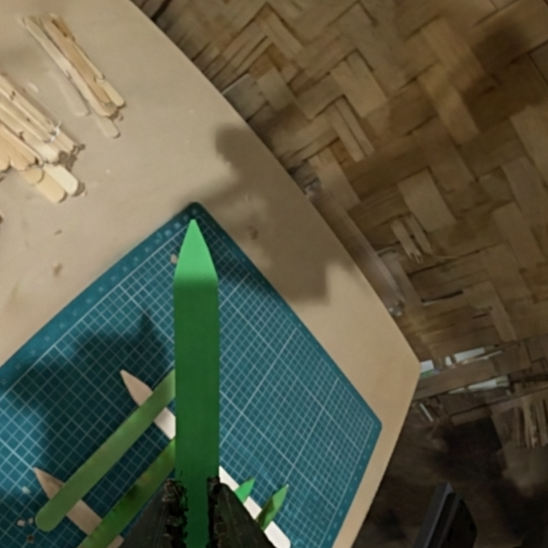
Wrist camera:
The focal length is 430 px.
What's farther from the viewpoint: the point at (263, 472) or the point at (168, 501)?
point at (263, 472)

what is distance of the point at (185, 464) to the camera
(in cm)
8.9

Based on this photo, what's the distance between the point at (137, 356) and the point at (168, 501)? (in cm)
14.9

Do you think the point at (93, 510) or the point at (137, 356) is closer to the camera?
point at (93, 510)

